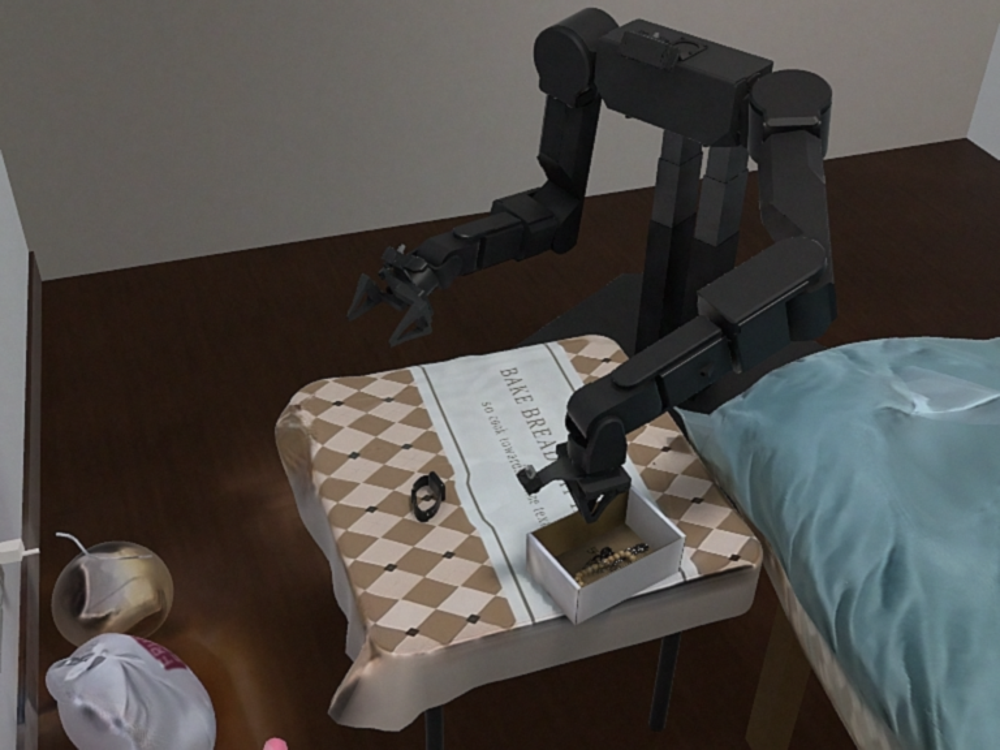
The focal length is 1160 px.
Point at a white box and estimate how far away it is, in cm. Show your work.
Location: (619, 526)
Edge pixels: (539, 585), (669, 520)
Span in pixels = sqrt((669 - 539)^2 + (585 - 520)^2) = 145 px
Actual span ≈ 20.1 cm
Depth = focal length * actual span / span in pixels = 1160 * 20.1 / 145 = 160.8 cm
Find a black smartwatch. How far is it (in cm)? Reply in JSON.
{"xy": [427, 481], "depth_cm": 174.4}
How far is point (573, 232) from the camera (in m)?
2.21
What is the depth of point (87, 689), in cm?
176.4
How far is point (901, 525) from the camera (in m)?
1.52
